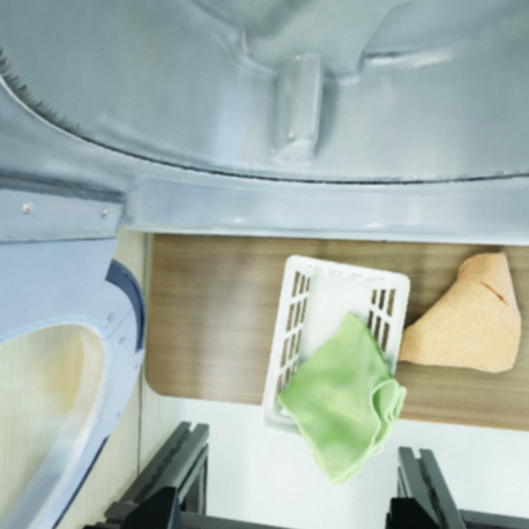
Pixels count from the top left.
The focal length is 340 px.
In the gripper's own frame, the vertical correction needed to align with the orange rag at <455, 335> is 9 centimeters down.
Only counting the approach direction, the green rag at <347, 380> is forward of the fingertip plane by 17 centimeters.
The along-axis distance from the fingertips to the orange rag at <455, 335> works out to 19 centimeters.
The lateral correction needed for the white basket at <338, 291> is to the right.
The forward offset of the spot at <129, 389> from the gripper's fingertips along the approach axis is 15 centimeters.
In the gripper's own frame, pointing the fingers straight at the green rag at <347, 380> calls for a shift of 5 centimeters to the right and 12 centimeters down.
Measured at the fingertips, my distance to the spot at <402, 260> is 27 centimeters.
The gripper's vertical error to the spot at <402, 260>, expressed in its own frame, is 4 centimeters down.
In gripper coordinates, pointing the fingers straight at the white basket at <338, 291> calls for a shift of 5 centimeters to the right and 7 centimeters down.
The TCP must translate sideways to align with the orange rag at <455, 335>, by 15 centimeters to the right.
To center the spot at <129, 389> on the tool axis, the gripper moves 12 centimeters to the left and 11 centimeters down.
